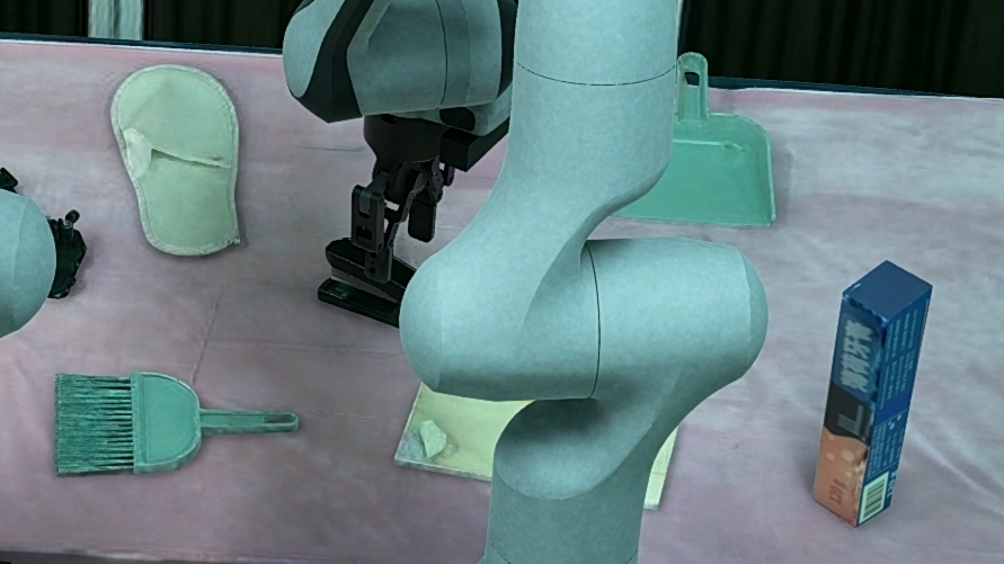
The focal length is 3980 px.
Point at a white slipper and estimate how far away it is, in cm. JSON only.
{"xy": [194, 139], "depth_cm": 352.8}
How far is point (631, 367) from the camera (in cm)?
273.0
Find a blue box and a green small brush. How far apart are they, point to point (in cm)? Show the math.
Blue box: at (865, 324), depth ≈ 304.5 cm
Green small brush: at (184, 423), depth ≈ 320.3 cm
Offset in the image plane ≈ 53.7 cm
Depth offset = 320.3 − 304.5 = 15.8 cm
Distance = √(offset in the image plane² + depth offset²) = √(53.7² + 15.8²) = 56.0 cm
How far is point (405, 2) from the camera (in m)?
3.047
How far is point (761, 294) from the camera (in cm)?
275.7
